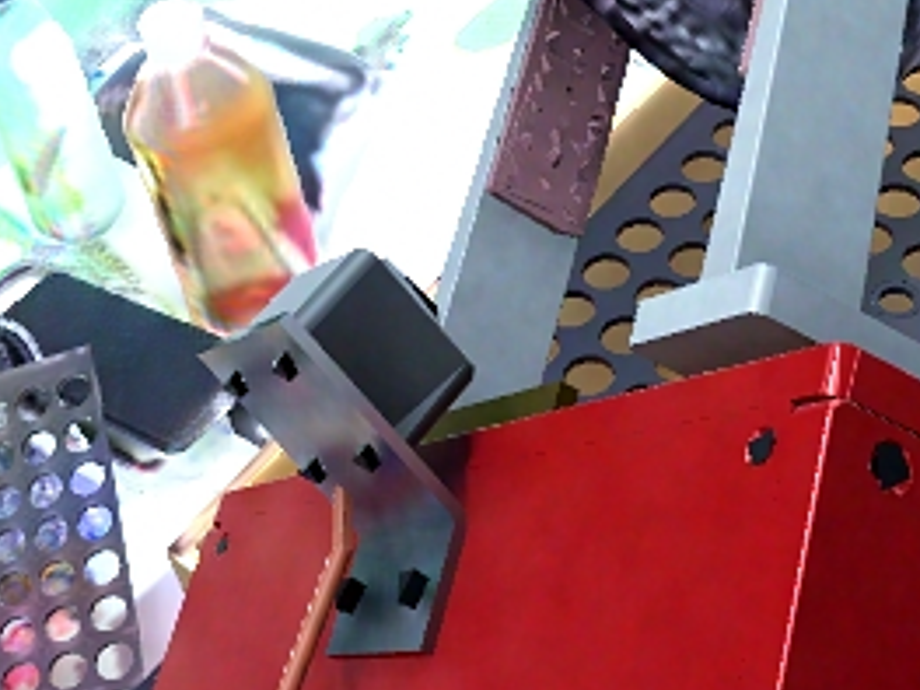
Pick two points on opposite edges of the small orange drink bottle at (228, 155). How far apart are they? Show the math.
Real span: about 6.6 cm
Edge pixels: (143, 186), (286, 135)
Span in pixels = sqrt((286 - 143)^2 + (186 - 135)^2) = 152 px
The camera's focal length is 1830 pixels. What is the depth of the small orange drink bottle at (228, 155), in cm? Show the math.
Distance = focal length * real span / span in pixels = 1830 * 6.6 / 152 = 79.5 cm
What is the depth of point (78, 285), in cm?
89.1
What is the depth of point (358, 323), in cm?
23.7
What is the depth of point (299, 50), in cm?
91.9
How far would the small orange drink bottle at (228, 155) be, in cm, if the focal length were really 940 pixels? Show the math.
Distance = focal length * real span / span in pixels = 940 * 6.6 / 152 = 40.8 cm
